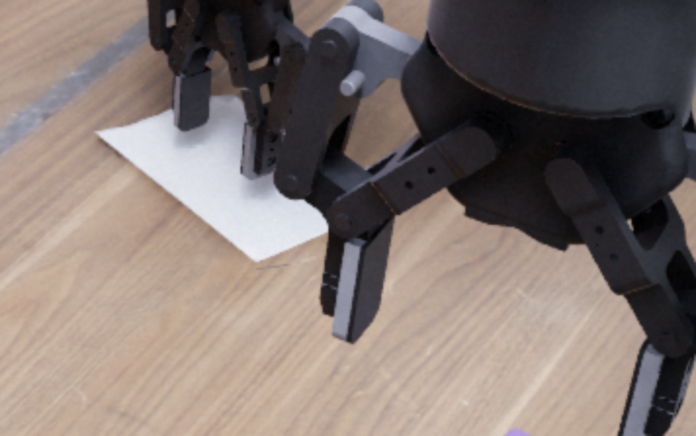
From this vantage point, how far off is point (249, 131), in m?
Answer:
1.186 m
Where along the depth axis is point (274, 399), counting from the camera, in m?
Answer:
1.078 m
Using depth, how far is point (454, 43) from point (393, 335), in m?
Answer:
0.611 m
